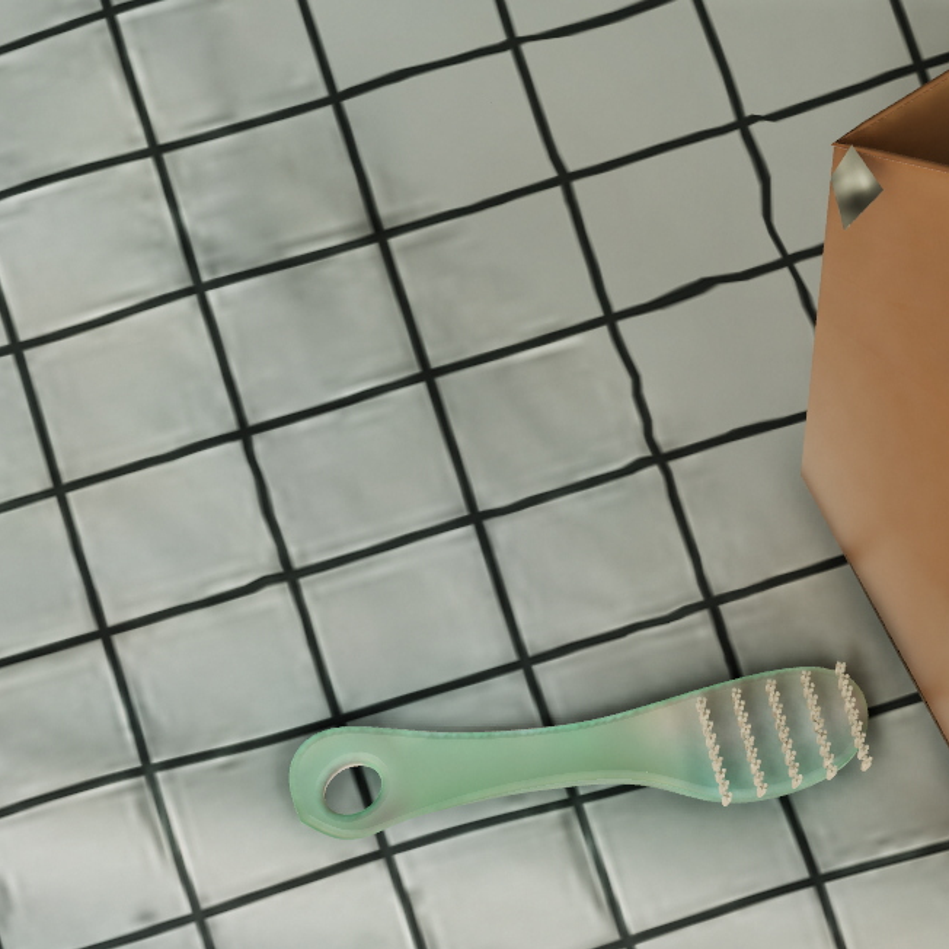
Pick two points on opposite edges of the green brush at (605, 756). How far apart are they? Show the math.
Physical size ≈ 14.2 cm
Edge pixels: (292, 798), (867, 722)
Size in pixels = √((867 - 292)² + (798 - 722)²) = 580 px
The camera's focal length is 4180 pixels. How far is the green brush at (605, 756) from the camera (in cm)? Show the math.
Depth = focal length · physical size / size in pixels = 4180 · 14.2 / 580 = 102.3 cm
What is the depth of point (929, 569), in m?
0.979
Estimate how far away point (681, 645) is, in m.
1.041
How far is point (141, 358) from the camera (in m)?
1.057
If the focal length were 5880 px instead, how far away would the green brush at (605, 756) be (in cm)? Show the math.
Depth = focal length · physical size / size in pixels = 5880 · 14.2 / 580 = 144.0 cm
